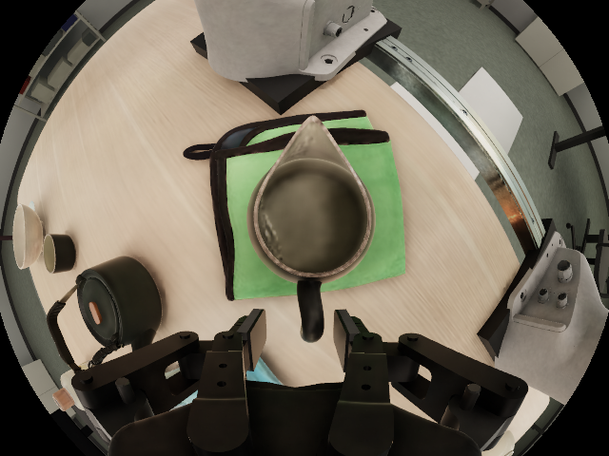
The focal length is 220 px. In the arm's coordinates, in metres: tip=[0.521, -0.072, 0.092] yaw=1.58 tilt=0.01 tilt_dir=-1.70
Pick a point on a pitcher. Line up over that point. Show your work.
Pitcher: pixel (304, 199)
Where the gripper would land: (301, 296)
Offset right in the picture: about 0.002 m
Offset up in the picture: about 0.083 m
Picture right, in the arm's axes = (cos(yaw), sin(yaw)) = (cos(1.58), sin(1.58)) = (-0.009, 1.000)
Picture up, in the arm's axes = (-sin(yaw), cos(yaw)) = (-1.000, -0.009)
Move = offset right * picture right + offset up * picture up = 0.002 * (-0.009, 1.000) + 0.083 * (-1.000, -0.009) = (-0.083, 0.001) m
Goal = tip + move = (0.521, -0.072) + (-0.083, 0.001) = (0.438, -0.071) m
Distance to move = sqrt((-0.083)^2 + 0.001^2) = 0.083 m
Lined up before moving (within 0.02 m)? 0.083 >= 0.02, so no
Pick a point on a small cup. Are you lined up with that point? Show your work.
Small cup: pixel (66, 258)
Where the gripper would land: (301, 296)
Offset right in the picture: about -0.327 m
Offset up in the picture: about 0.019 m
Picture right, in the arm's axes = (cos(yaw), sin(yaw)) = (cos(1.58), sin(1.58)) = (-0.009, 1.000)
Picture up, in the arm's axes = (-sin(yaw), cos(yaw)) = (-1.000, -0.009)
Move = offset right * picture right + offset up * picture up = -0.327 * (-0.009, 1.000) + 0.019 * (-1.000, -0.009) = (-0.016, -0.327) m
Goal = tip + move = (0.521, -0.072) + (-0.016, -0.327) = (0.505, -0.399) m
Distance to move = sqrt((-0.016)^2 + (-0.327)^2) = 0.327 m
Lined up (within 0.02 m)? 0.327 >= 0.02, so no
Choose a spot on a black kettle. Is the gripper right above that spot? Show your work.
Black kettle: pixel (115, 273)
Where the gripper would land: (301, 296)
Offset right in the picture: about -0.168 m
Offset up in the picture: about 0.020 m
Picture right, in the arm's axes = (cos(yaw), sin(yaw)) = (cos(1.58), sin(1.58)) = (-0.009, 1.000)
Picture up, in the arm's axes = (-sin(yaw), cos(yaw)) = (-1.000, -0.009)
Move = offset right * picture right + offset up * picture up = -0.168 * (-0.009, 1.000) + 0.020 * (-1.000, -0.009) = (-0.018, -0.168) m
Goal = tip + move = (0.521, -0.072) + (-0.018, -0.168) = (0.503, -0.240) m
Distance to move = sqrt((-0.018)^2 + (-0.168)^2) = 0.169 m
Lined up (within 0.02 m)? 0.169 >= 0.02, so no
